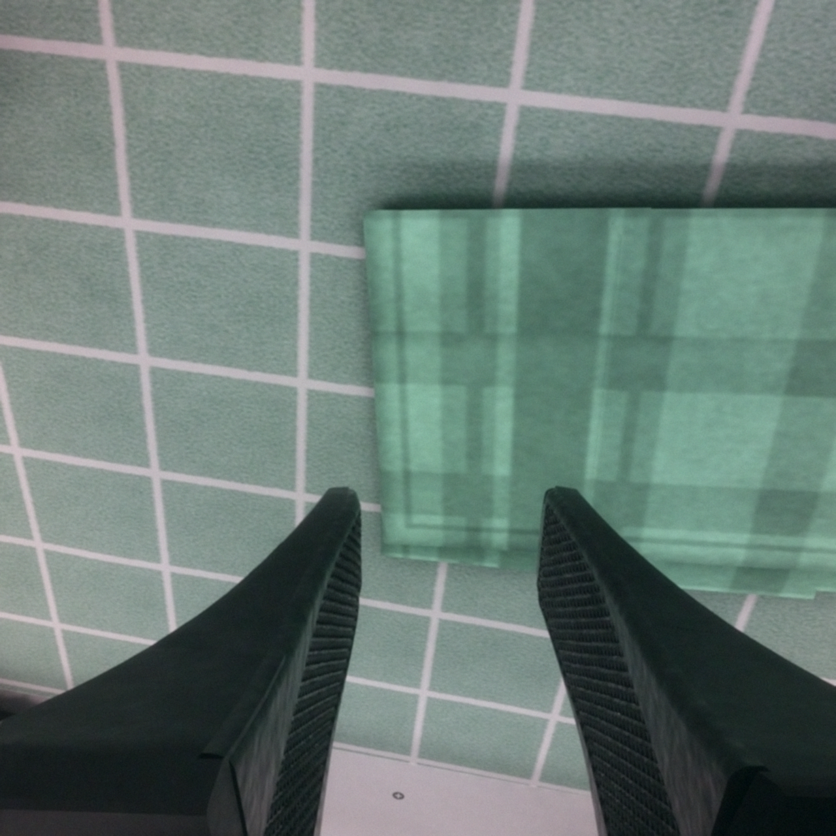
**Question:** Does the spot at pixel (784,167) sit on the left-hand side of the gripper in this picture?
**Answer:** No

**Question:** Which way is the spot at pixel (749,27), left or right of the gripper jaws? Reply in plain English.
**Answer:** Right, judging by the image.

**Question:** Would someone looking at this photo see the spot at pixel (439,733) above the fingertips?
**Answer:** No.

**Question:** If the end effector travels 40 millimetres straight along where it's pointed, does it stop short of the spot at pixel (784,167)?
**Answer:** Yes

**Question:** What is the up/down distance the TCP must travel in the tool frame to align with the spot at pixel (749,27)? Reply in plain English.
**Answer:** Target offset 84 millimetres up.

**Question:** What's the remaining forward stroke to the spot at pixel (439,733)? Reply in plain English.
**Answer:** Something like 69 millimetres.

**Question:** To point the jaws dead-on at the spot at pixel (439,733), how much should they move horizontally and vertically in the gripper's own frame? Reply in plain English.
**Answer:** 2 millimetres to the left and 144 millimetres down, roughly.

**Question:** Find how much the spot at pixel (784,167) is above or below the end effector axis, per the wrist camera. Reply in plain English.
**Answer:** The spot at pixel (784,167) is 58 millimetres up.

